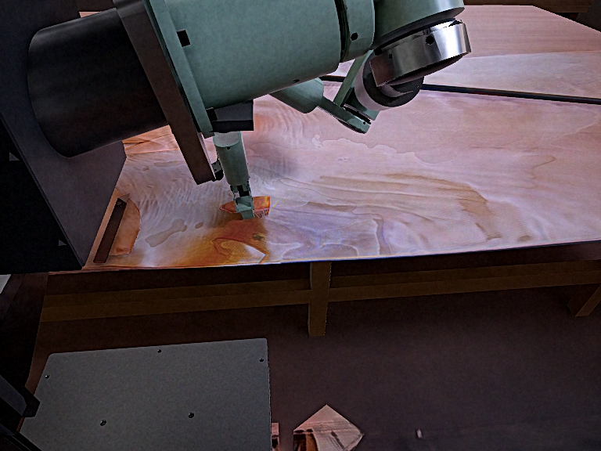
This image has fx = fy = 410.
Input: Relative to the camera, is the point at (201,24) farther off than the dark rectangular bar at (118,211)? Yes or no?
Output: No.
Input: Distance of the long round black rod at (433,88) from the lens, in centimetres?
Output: Roughly 116.7 centimeters.
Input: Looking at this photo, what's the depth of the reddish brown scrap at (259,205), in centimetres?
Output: Roughly 82.1 centimeters.
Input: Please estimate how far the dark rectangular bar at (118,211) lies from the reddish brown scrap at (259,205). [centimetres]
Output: Roughly 27.5 centimeters.
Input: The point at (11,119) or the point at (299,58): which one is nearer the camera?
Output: The point at (11,119).
